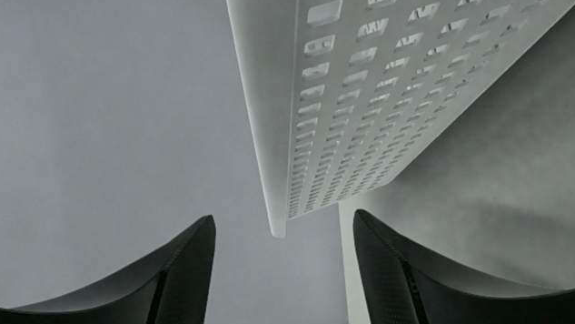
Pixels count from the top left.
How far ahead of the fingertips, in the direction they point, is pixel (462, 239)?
1.7 centimetres
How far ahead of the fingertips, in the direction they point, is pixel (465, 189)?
3.5 centimetres
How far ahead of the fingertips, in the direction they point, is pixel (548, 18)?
3.0 centimetres
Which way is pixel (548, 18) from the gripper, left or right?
right
